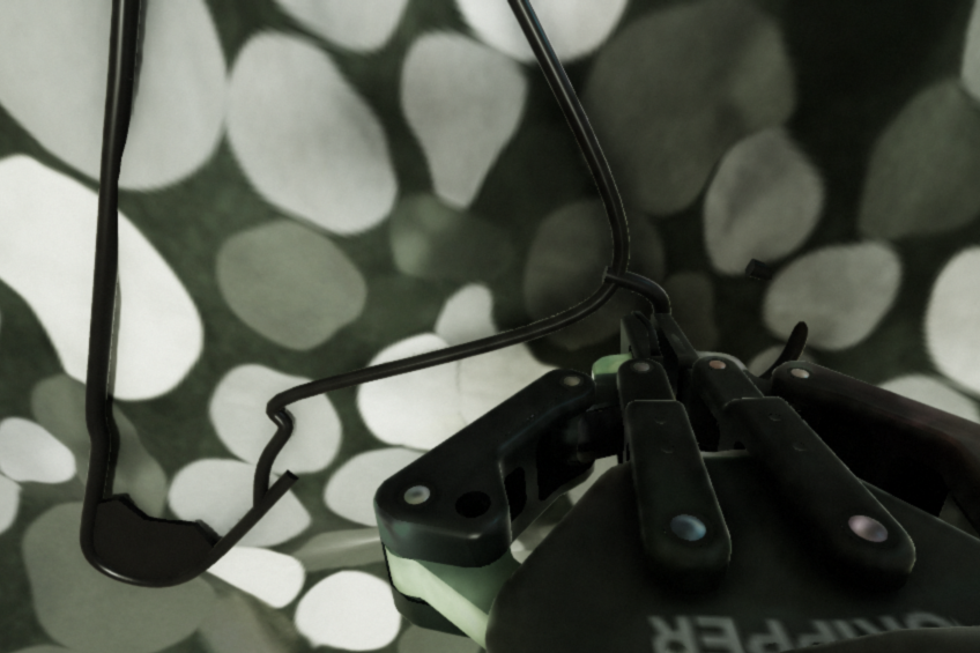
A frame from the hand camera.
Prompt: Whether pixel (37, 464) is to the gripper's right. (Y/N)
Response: N

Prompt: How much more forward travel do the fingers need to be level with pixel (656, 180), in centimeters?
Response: Looks like 0.8 cm.

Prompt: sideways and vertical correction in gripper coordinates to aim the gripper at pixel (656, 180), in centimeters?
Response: Go 0.2 cm right and 5.1 cm up.

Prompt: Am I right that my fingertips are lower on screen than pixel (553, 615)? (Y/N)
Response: N.

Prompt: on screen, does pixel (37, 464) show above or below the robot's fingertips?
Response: Pixel (37, 464) appears below the robot's fingertips in the picture.

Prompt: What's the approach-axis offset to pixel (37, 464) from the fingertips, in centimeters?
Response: Roughly 1.1 cm ahead of the tips.

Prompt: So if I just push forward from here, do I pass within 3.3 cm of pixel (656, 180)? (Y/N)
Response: N

